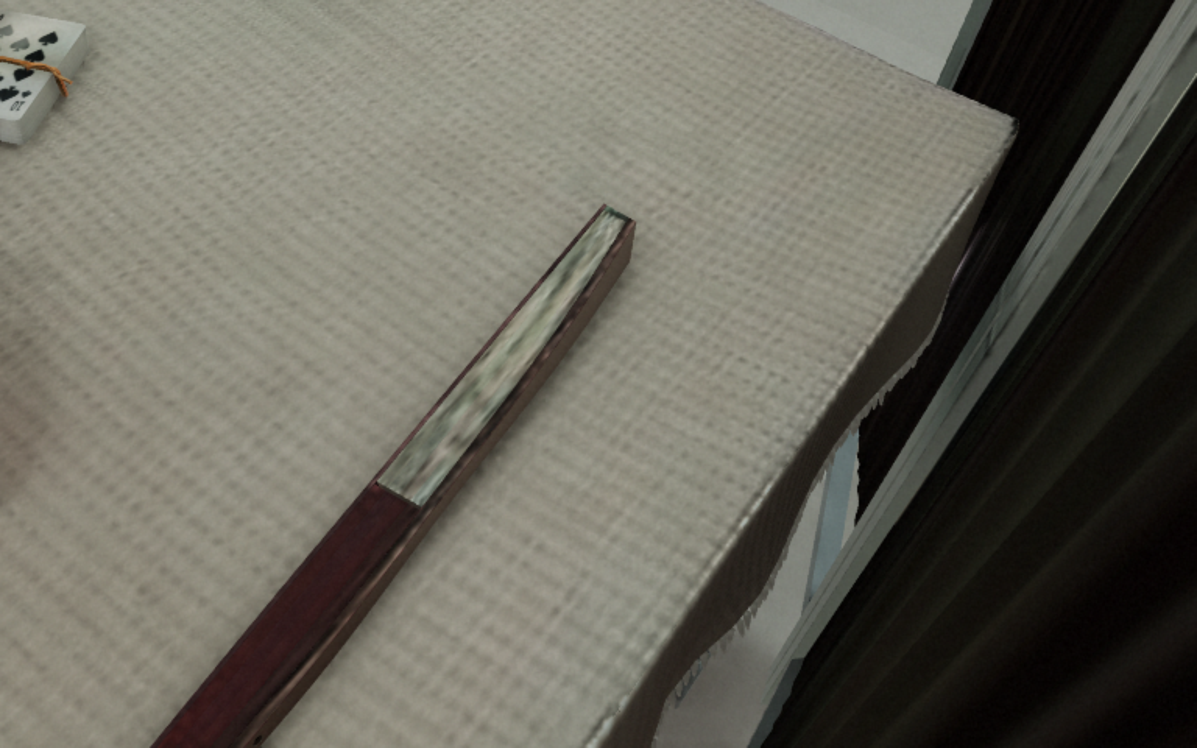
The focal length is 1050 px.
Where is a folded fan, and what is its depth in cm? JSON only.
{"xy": [312, 606], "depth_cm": 41.8}
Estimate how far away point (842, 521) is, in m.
1.15
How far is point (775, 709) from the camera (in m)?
1.01
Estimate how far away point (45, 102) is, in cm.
58.2
